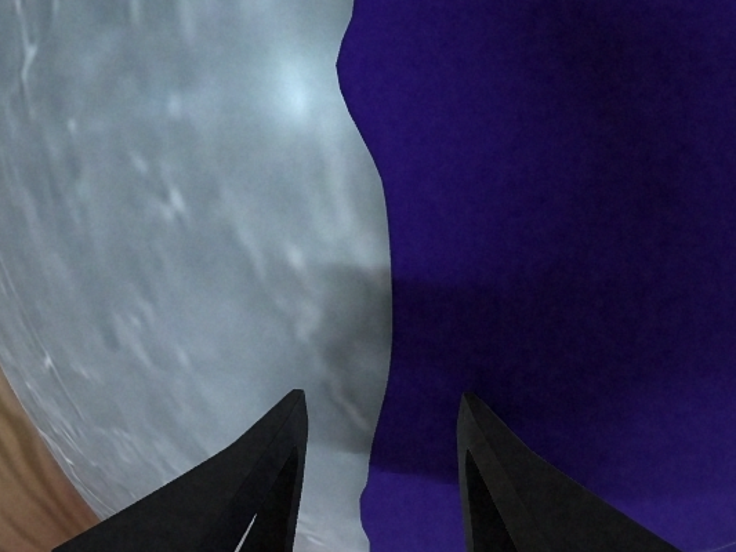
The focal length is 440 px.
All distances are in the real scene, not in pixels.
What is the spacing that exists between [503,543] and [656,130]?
0.304ft

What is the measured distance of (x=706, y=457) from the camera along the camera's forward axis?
0.094 metres

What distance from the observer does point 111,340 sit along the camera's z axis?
15.2 centimetres

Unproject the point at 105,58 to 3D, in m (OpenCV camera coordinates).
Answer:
(-0.075, -0.061, 0.098)

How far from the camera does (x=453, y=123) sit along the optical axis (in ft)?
0.262

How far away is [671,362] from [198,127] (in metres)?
0.130

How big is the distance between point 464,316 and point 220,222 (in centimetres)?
6.7

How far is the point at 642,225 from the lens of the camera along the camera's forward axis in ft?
0.247

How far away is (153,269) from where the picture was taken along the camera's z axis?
12.6cm

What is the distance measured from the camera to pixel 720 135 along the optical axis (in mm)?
61

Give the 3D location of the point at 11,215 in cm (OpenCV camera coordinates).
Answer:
(-15.2, -2.5, 14.1)

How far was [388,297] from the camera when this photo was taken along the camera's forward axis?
4.22 inches

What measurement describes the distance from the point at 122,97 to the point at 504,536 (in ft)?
0.488

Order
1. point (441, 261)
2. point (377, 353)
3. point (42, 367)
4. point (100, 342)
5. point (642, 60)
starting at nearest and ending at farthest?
point (642, 60)
point (441, 261)
point (377, 353)
point (100, 342)
point (42, 367)

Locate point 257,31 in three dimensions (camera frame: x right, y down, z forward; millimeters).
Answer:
(-25, -55, 85)

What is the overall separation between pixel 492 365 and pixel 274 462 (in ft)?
0.182

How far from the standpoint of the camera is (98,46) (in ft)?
0.316

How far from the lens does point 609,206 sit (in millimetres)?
77

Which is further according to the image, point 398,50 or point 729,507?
point 729,507

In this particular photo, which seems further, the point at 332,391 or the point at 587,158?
the point at 332,391

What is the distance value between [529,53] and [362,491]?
145 millimetres

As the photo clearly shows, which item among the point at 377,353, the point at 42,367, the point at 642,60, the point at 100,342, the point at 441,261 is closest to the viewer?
the point at 642,60

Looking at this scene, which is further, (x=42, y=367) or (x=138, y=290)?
(x=42, y=367)
